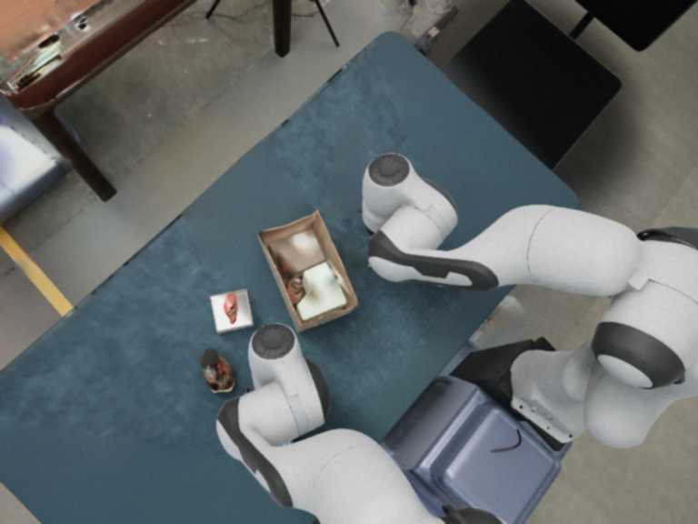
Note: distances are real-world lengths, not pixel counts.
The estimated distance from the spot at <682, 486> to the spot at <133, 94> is 2.62 metres.
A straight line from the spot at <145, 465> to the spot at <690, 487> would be 2.01 metres long.
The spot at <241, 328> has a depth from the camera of 1.23 metres.
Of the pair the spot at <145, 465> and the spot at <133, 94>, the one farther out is the spot at <133, 94>.
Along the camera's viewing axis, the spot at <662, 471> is 2.05 metres out.
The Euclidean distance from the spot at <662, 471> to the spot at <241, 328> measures 1.78 metres.
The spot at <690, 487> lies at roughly 2.04 metres from the camera.
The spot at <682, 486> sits 2.04 metres from the camera.
